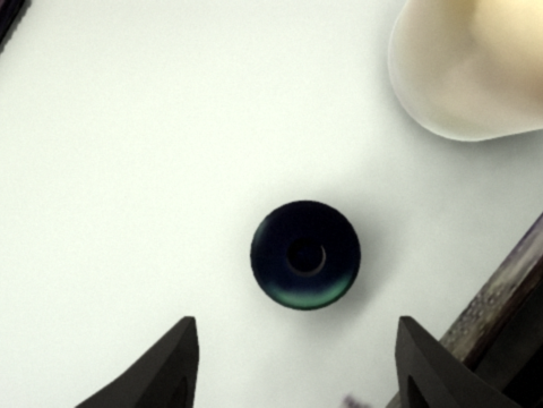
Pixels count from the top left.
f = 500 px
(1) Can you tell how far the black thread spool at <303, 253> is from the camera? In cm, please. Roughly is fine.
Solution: 16 cm
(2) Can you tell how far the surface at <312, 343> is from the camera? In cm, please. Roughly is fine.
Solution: 19 cm
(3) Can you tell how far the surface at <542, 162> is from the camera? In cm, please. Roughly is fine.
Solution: 18 cm
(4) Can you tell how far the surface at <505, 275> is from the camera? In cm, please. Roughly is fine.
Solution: 18 cm
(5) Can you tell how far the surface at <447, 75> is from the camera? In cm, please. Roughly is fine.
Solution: 12 cm
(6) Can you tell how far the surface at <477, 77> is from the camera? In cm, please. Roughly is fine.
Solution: 11 cm
